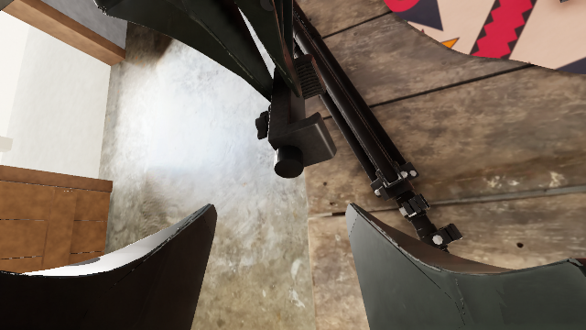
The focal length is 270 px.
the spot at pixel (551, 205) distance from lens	28.2cm.
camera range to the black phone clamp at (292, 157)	14.8cm.
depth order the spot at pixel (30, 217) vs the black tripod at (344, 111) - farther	The spot at pixel (30, 217).
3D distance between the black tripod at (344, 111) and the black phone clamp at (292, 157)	22.3cm.
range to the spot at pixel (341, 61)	42.0cm.
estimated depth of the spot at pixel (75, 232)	127.3cm.
